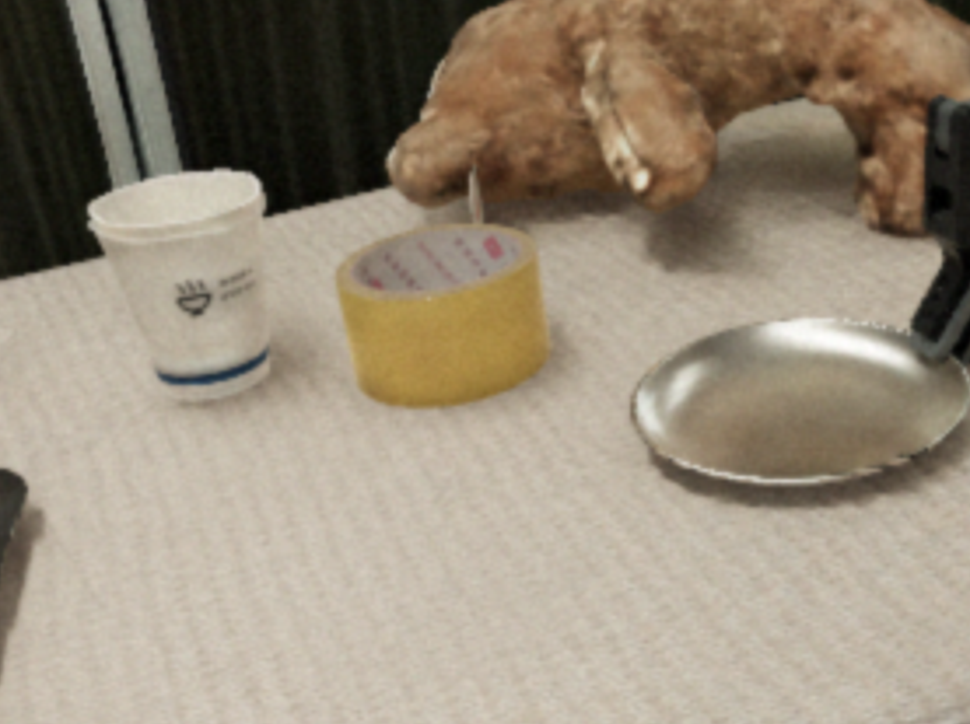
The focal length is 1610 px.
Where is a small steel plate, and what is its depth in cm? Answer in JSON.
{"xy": [821, 372], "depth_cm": 70.0}
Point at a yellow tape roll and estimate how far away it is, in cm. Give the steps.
Location: (439, 348)
Edge pixels: (347, 330), (545, 300)
Apparent size = √((545 − 347)² + (330 − 300)²) = 200 px
Physical size ≈ 8.9 cm
Depth = focal length × physical size / apparent size = 1610 × 8.9 / 200 = 71.6 cm
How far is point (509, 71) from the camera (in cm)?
87.8
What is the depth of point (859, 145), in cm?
84.8
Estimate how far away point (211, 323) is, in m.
0.722
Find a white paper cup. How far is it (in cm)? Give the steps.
Location: (197, 194)
Edge pixels: (94, 217), (258, 194)
Apparent size = √((258 − 94)² + (217 − 194)²) = 166 px
Physical size ≈ 7.3 cm
Depth = focal length × physical size / apparent size = 1610 × 7.3 / 166 = 70.8 cm
